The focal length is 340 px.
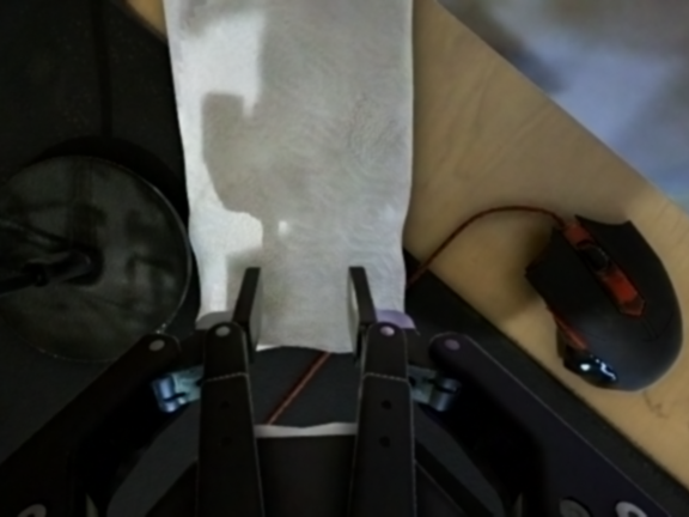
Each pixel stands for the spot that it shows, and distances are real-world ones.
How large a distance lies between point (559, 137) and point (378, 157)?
128mm

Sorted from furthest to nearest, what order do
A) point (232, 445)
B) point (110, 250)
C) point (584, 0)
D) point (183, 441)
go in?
1. point (584, 0)
2. point (183, 441)
3. point (110, 250)
4. point (232, 445)

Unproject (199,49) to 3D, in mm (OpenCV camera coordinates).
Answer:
(-84, -119, 186)

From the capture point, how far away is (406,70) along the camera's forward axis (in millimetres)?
193

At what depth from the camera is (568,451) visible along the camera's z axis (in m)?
0.08

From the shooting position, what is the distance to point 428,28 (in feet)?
0.71

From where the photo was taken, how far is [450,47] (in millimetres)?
219

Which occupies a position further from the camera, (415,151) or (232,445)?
(415,151)

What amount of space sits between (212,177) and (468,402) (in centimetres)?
16.5

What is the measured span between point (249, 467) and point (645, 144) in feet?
2.92

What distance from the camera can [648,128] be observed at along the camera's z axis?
667 millimetres

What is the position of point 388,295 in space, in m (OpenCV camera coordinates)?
(0.022, 0.020, 0.194)

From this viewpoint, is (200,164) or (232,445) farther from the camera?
(200,164)

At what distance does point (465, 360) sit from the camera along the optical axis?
100 millimetres

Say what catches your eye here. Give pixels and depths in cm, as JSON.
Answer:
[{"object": "red cable", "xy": [541, 210], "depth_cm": 22.4}, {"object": "black computer mouse", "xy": [617, 305], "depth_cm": 21.3}, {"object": "black desk lamp", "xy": [59, 245], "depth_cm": 17.9}]

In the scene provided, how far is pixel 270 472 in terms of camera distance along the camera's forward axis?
7.1 centimetres

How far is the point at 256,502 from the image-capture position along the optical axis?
0.199ft

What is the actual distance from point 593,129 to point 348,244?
78.1 cm
